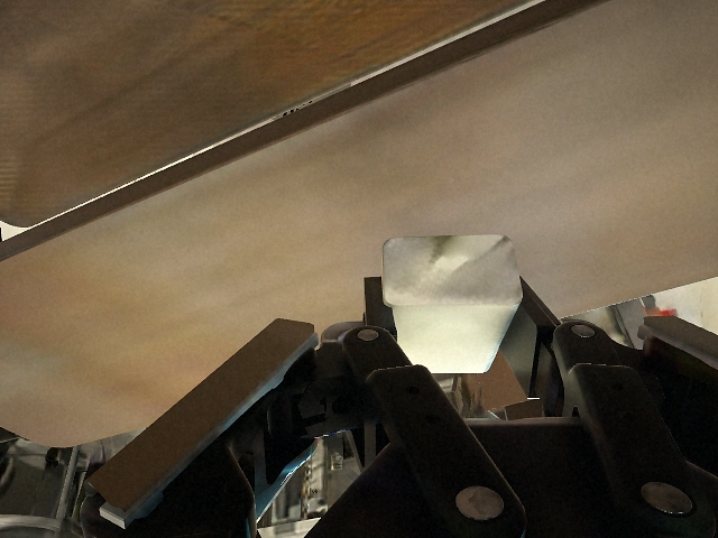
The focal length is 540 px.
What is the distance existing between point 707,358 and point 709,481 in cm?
3.5

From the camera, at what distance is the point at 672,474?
0.252 feet

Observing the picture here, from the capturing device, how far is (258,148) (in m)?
0.186

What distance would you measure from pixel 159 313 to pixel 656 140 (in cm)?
21.8

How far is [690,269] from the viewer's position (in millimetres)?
236

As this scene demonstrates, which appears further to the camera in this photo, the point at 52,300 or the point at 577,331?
the point at 52,300

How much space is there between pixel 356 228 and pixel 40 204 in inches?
10.61

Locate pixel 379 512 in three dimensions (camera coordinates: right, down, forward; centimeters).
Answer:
(0.3, 3.6, 7.8)

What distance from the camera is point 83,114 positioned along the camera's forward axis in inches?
12.58

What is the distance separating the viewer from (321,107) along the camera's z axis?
18.5 centimetres

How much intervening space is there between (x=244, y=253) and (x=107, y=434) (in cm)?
20.1

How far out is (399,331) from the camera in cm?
15.6

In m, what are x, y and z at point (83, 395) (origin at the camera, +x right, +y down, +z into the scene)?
(-0.158, 0.072, 0.308)

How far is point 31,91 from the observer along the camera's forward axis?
12.14 inches

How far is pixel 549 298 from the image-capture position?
0.249 metres

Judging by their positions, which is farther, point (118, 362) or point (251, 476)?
point (118, 362)

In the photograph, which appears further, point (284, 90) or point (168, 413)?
point (284, 90)
